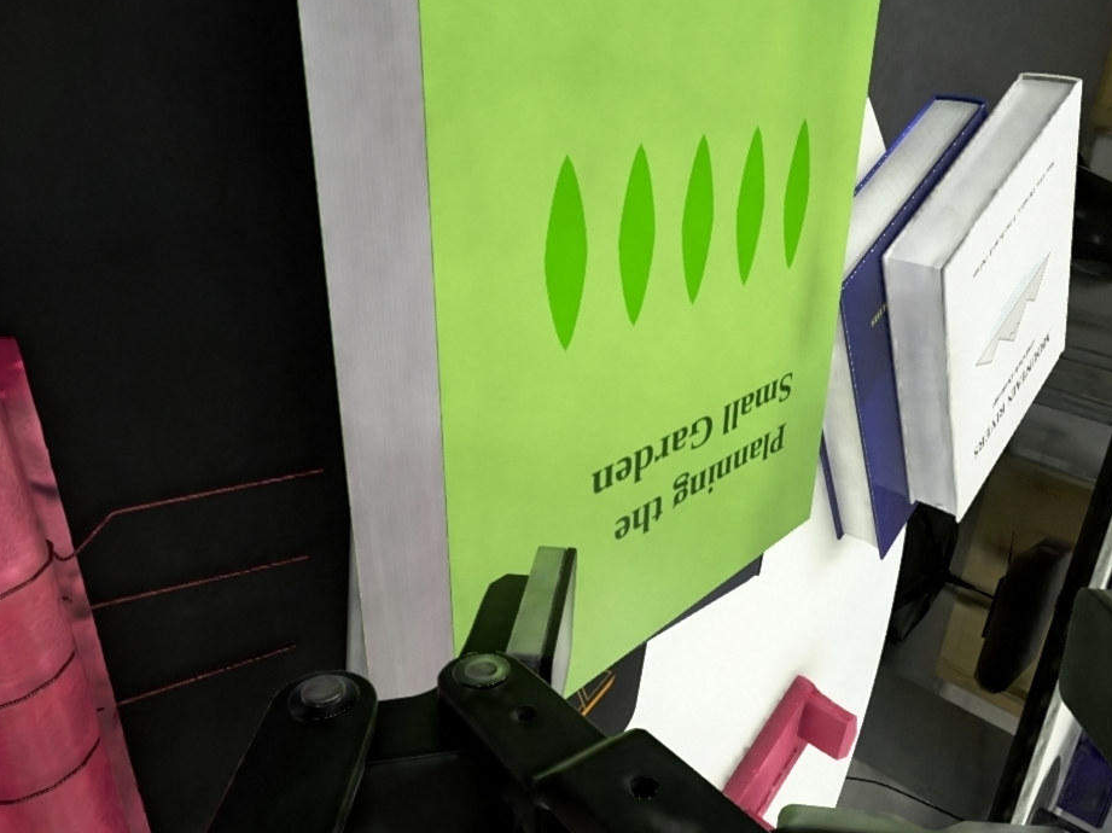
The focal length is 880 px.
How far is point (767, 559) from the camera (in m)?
0.568
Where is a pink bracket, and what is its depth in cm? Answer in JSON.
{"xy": [786, 743], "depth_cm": 65.2}
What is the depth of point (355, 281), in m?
0.201
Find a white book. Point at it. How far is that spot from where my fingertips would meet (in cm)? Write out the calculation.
Where the fingertips would meet: pixel (806, 582), depth ≈ 16.5 cm
White book: pixel (1000, 315), depth ≈ 54.4 cm
Ahead = object depth − fingertip depth = 54.4 − 16.5 = 37.9 cm
Right of the fingertips ≈ 20.3 cm
Down from the fingertips ≈ -7.3 cm
Straight-line distance = √(ahead² + right² + down²) = √(37.9² + 20.3² + (-7.3)²) = 43.6 cm
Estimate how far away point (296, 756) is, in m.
0.093
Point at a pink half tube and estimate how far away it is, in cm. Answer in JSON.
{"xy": [38, 646], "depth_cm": 20.4}
